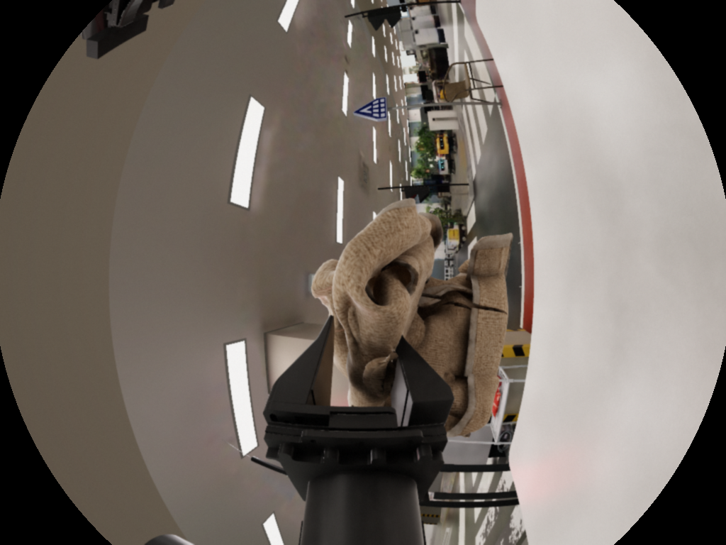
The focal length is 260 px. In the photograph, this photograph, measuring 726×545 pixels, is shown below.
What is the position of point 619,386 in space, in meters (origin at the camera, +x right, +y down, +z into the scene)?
(0.254, 0.113, 0.142)

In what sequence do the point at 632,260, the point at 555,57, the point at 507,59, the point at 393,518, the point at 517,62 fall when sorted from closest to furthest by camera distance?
the point at 393,518 → the point at 632,260 → the point at 555,57 → the point at 517,62 → the point at 507,59

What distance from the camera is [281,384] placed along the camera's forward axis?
11.2 centimetres

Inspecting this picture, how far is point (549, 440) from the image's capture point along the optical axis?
0.262 m

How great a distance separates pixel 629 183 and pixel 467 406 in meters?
0.257

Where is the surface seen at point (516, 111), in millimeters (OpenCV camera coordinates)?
(328, -345, 400)

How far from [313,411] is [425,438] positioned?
5.0 cm

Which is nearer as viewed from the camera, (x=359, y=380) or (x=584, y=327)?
(x=359, y=380)

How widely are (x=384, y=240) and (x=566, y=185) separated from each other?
0.330m

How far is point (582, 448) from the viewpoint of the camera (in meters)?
0.171

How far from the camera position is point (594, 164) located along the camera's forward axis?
0.618ft

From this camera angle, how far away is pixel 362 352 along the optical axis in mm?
137

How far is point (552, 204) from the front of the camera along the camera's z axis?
324mm

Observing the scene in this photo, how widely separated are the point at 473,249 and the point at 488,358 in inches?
4.16

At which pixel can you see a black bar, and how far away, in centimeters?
(474, 467), 133.4 centimeters

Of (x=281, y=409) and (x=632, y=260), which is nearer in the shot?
(x=281, y=409)

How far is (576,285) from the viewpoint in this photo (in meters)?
0.260

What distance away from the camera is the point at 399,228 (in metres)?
0.133
